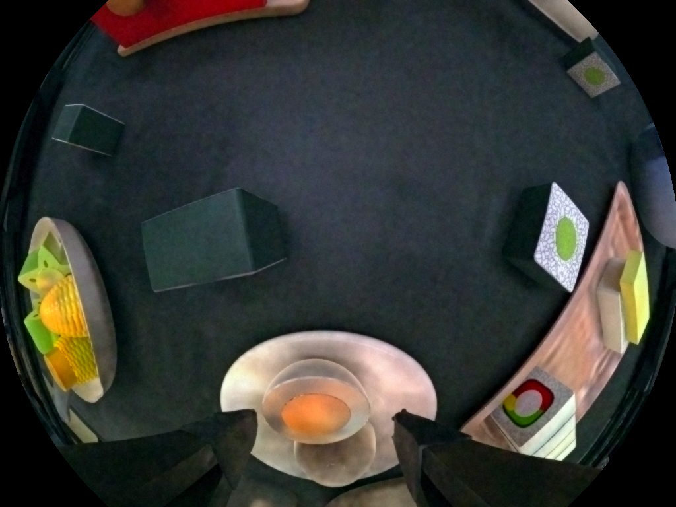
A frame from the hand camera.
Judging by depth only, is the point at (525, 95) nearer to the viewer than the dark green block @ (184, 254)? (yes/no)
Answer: no
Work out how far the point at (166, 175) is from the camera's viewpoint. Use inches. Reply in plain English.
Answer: The camera is separated from the point at (166, 175) by 3.4 in.
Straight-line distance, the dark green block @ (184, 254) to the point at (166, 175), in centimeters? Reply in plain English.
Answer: In the real scene, the dark green block @ (184, 254) and the point at (166, 175) are separated by 6.5 cm, point to point.
